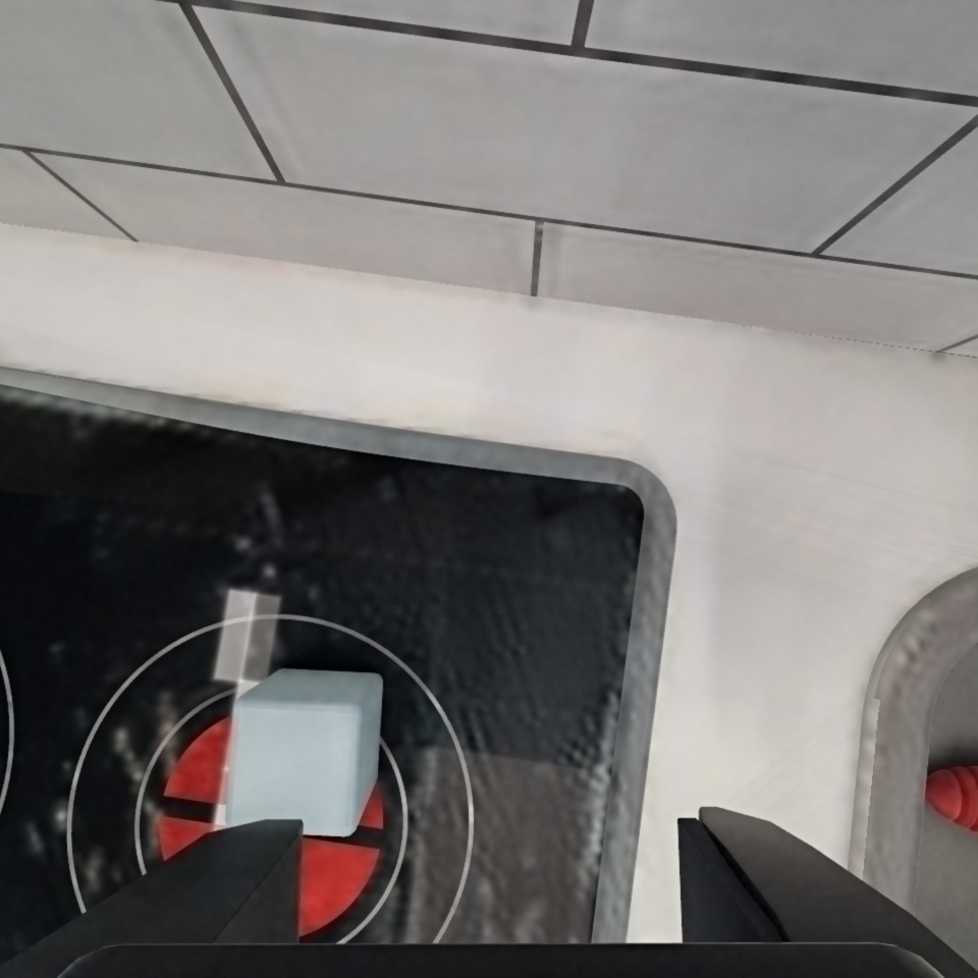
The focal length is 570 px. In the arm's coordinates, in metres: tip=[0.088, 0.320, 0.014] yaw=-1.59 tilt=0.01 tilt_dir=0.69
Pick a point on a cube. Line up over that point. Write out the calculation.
Cube: pixel (324, 744)
Where the gripper would land: (483, 744)
Gap right in the picture ≈ -0.029 m
Gap up in the picture ≈ 0.008 m
Picture right, in the arm's axes = (cos(yaw), sin(yaw)) = (cos(-1.59), sin(-1.59)) = (-0.019, -1.000)
Picture up, in the arm's axes = (-sin(yaw), cos(yaw)) = (1.000, -0.019)
Move = gap right × picture right + gap up × picture up = -0.029 × (-0.019, -1.000) + 0.008 × (1.000, -0.019) = (0.009, 0.029) m
Goal = tip + move = (0.088, 0.320) + (0.009, 0.029) = (0.097, 0.349) m
Distance to move = √(0.009² + 0.029²) = 0.030 m
Lined up to begin with (within 0.02 m)? 0.030 ≥ 0.02, so no
